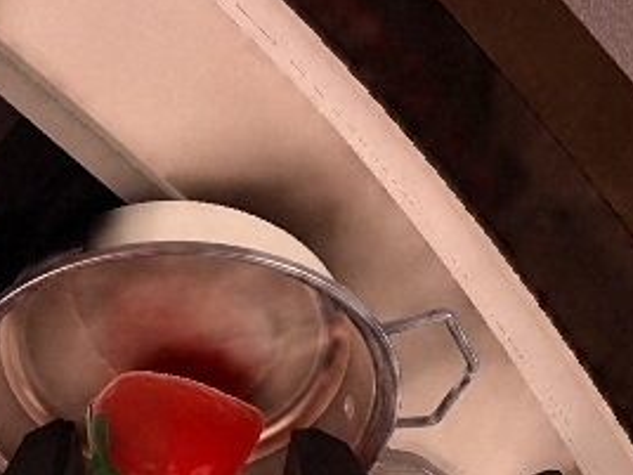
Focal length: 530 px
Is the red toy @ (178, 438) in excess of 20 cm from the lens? no
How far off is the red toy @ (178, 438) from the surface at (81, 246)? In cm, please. 4.6 cm
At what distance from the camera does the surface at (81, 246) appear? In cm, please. 9.1 cm
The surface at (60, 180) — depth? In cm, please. 10.3 cm
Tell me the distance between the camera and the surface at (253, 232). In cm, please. 10.3 cm
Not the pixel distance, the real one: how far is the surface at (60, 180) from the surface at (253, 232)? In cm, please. 4.4 cm
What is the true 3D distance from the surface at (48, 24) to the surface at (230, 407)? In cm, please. 9.7 cm
